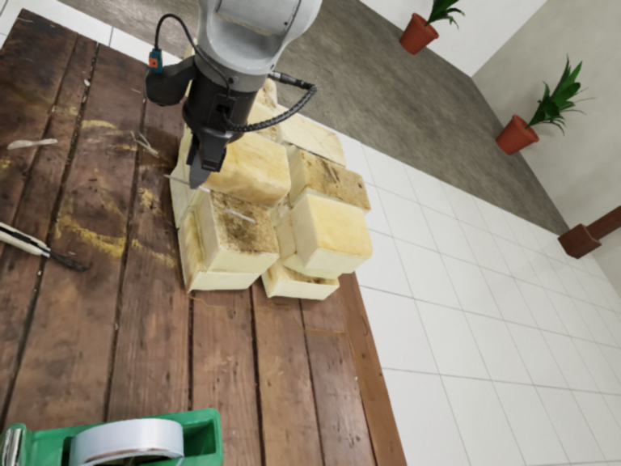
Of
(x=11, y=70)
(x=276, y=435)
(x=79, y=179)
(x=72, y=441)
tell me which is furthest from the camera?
(x=11, y=70)

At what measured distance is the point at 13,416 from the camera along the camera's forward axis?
1.439 ft

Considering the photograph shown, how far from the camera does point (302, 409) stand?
63.5cm

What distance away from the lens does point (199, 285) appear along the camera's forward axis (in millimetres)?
642

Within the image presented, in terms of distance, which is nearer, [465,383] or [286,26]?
[286,26]

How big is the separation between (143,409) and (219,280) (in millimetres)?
198

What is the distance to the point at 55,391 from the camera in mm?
472

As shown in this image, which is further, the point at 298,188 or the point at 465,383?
the point at 465,383

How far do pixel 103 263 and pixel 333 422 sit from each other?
0.388 m

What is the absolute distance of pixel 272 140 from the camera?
732 millimetres

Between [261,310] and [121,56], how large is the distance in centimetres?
56.9

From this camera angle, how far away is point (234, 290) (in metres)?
0.691

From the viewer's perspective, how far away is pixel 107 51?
2.800 feet

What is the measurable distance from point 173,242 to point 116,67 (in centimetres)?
39.4

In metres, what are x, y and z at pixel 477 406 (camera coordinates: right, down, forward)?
(0.778, 0.809, 2.106)

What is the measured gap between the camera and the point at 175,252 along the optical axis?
26.28 inches

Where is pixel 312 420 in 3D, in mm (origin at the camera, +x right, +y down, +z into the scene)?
(3, 263, 634)
